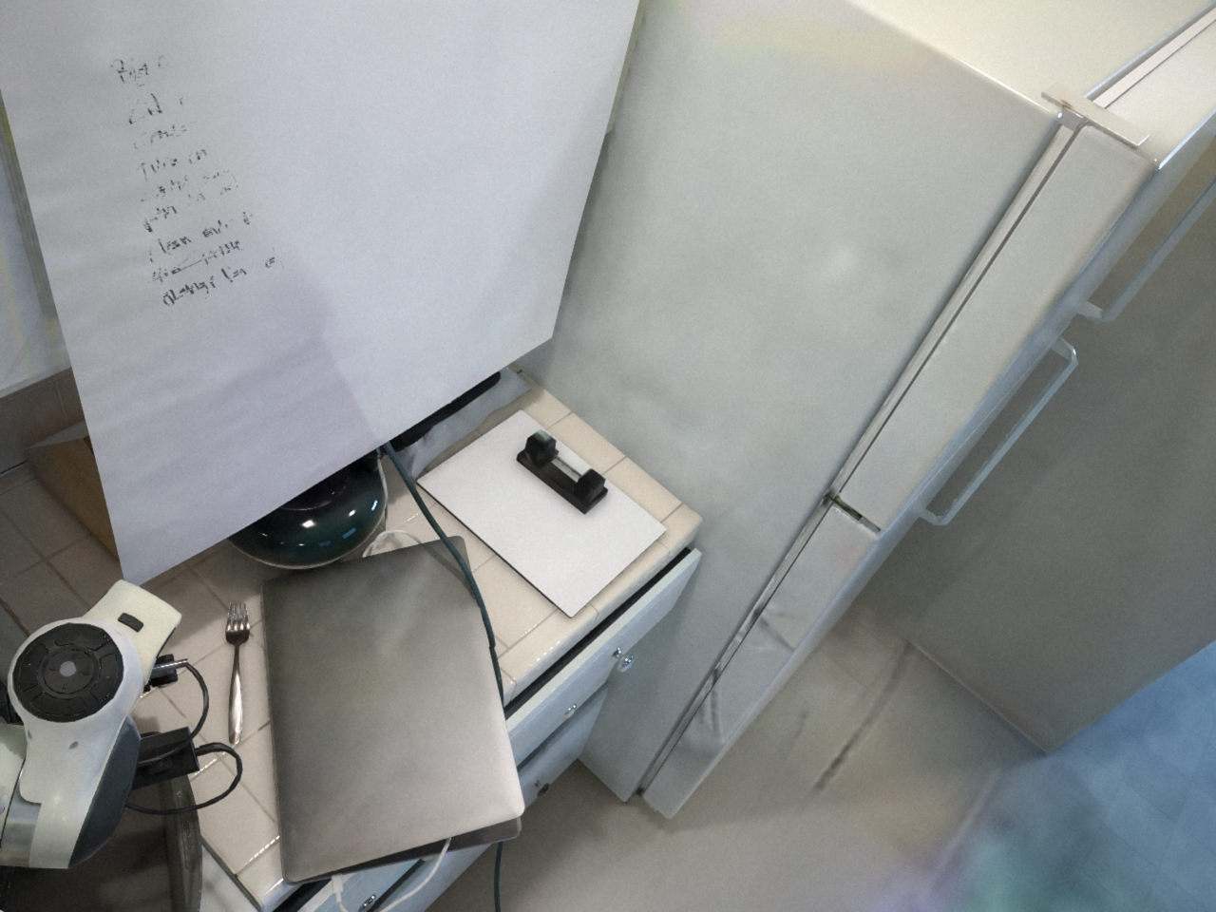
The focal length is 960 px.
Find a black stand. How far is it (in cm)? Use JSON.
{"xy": [537, 451], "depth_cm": 136.4}
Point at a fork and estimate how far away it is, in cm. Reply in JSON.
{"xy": [237, 712], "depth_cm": 106.8}
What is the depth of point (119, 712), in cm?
70.3
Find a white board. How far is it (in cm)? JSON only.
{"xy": [491, 499], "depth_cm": 133.8}
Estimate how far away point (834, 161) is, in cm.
100.2
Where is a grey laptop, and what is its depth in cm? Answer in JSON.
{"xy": [349, 756], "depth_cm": 103.7}
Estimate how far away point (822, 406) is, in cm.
117.1
